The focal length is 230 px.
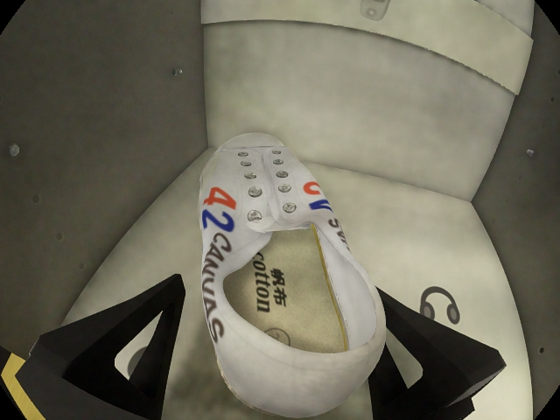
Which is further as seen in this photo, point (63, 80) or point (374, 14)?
point (374, 14)

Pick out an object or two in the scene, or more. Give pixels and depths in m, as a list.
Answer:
- white canvas shoe (279, 301): 0.118 m

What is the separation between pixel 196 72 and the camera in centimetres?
20.9

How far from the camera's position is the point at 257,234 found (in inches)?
5.42

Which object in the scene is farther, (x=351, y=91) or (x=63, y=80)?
(x=351, y=91)

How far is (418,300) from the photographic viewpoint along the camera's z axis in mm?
134

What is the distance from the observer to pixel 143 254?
0.15 meters

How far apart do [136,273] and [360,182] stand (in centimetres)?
23.4

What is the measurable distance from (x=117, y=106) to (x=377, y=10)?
0.24 m

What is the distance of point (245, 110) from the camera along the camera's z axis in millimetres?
245

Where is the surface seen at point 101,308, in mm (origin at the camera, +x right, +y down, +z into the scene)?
(-123, 68, 112)

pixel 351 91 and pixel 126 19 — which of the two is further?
pixel 351 91

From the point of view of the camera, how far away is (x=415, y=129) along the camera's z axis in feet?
0.69

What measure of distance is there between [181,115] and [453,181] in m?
0.33

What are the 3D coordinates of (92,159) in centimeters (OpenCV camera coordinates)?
(-13.0, -3.5, 11.7)

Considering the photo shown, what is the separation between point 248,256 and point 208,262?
30 mm

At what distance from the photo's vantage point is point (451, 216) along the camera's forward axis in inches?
8.21

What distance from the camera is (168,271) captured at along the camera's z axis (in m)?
0.14
